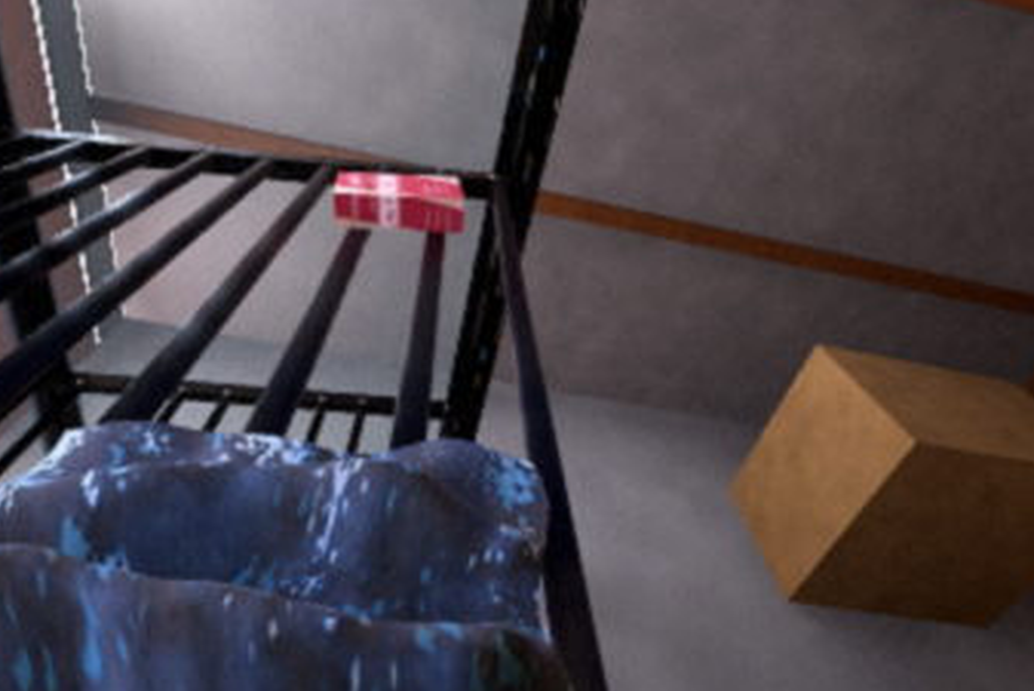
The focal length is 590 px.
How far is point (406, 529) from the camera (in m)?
0.144
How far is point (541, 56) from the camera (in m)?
0.453
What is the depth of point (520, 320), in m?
0.287
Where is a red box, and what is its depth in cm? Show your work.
Pixel: (360, 210)
Edges: (334, 199), (463, 205)
Size in the image = √((463 − 334)² + (205 − 199)²) = 129 px
Real size ≈ 8.1 cm
Depth = focal length × real size ÷ size in the image = 590 × 8.1 ÷ 129 = 37.0 cm
